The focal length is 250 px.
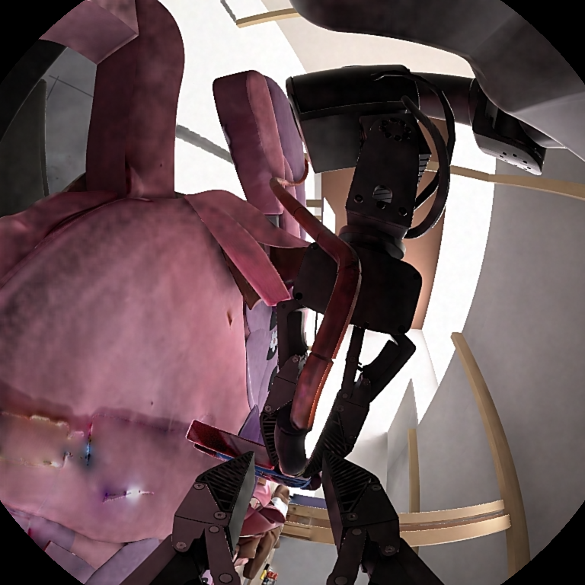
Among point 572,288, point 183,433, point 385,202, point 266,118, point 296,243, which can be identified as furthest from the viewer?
point 572,288

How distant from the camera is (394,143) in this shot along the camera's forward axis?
0.441ft

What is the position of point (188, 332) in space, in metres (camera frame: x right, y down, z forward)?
(-0.099, 0.038, 0.220)

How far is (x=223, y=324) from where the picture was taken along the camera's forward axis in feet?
0.94

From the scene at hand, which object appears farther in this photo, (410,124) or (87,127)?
(87,127)

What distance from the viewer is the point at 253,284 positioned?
0.27 metres

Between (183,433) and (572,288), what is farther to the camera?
(572,288)

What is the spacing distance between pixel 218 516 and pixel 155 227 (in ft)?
0.64

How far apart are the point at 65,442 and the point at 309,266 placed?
0.638 feet

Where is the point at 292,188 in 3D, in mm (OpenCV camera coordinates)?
(-1, -245, 548)

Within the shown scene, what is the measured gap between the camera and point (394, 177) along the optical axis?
132mm

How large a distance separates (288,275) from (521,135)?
42.0cm

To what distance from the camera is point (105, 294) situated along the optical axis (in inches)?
5.10

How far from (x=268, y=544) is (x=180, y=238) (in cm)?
129.9

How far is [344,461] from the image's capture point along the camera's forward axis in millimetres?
120

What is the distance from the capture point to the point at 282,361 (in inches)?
6.88

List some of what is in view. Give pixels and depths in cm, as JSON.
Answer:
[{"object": "orange air hose", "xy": [339, 247], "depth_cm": 13.0}]

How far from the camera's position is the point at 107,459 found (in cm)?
10.8
